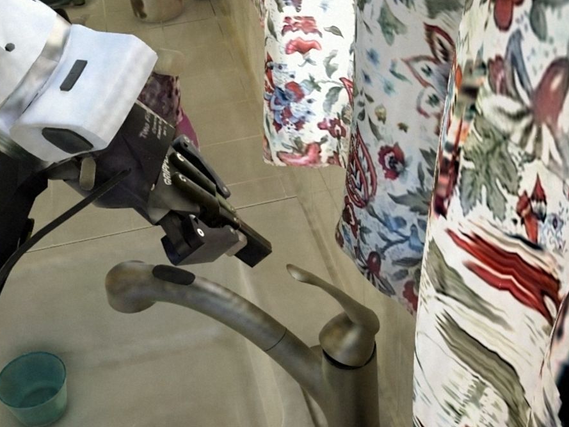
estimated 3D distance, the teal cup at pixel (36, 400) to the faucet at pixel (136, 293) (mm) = 487
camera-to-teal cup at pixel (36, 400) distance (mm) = 1116
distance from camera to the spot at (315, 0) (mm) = 557
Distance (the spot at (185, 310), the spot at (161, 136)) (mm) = 690
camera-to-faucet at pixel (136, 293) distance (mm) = 726
